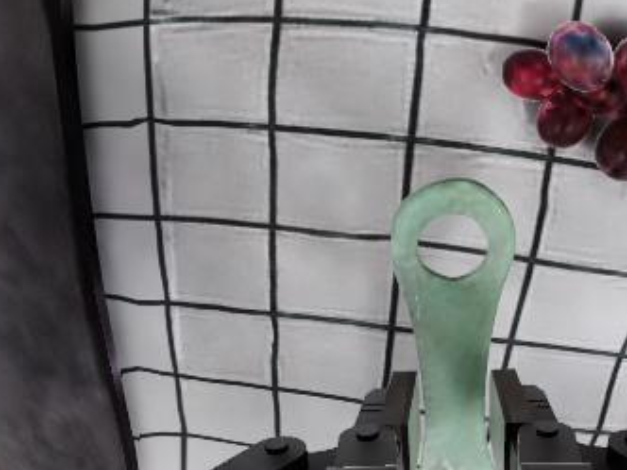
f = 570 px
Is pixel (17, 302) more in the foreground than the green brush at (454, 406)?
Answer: No.
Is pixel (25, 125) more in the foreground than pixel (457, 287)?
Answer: No.
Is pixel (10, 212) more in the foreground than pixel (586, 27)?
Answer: No.
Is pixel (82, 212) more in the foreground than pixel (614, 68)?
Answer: No.
